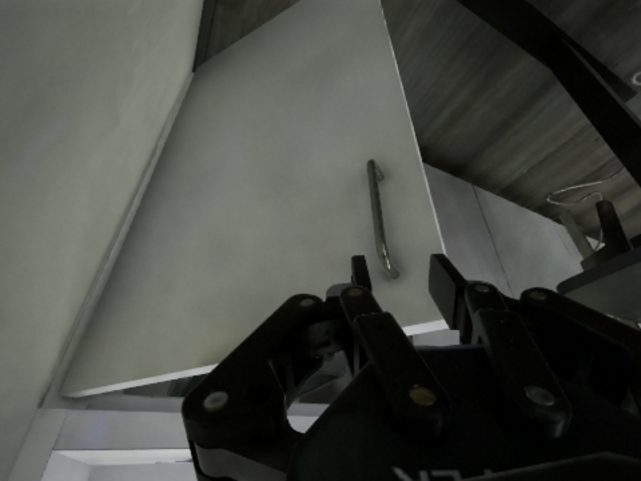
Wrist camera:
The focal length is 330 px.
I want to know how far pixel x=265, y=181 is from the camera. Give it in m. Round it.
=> 0.39 metres.
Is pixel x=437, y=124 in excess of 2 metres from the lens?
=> No.
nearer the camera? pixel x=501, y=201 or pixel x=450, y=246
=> Pixel x=450, y=246.
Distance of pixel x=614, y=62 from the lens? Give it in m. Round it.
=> 0.84 metres.
